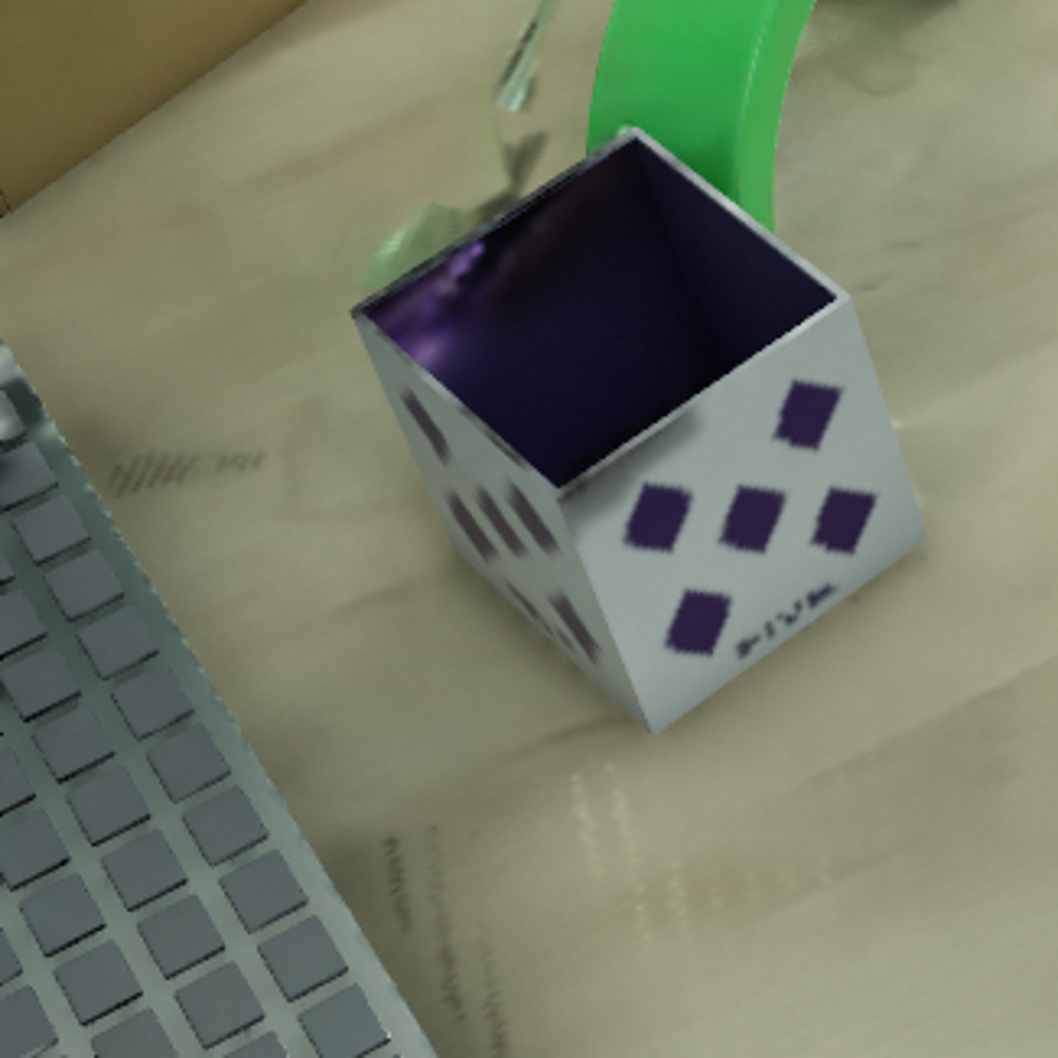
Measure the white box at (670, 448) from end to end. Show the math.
Real span ≈ 11.1 cm
Endpoints: (500, 212), (800, 627)
Span in pixels = √((800 - 500)² + (627 - 212)²) = 512 px
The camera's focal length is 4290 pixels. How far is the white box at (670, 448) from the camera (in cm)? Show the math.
Depth = focal length · real span / span in pixels = 4290 · 11.1 / 512 = 93.0 cm
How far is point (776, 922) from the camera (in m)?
0.871
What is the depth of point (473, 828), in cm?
90.0
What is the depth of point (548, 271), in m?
0.944
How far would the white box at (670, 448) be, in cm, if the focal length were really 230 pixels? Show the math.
Depth = focal length · real span / span in pixels = 230 · 11.1 / 512 = 5.0 cm
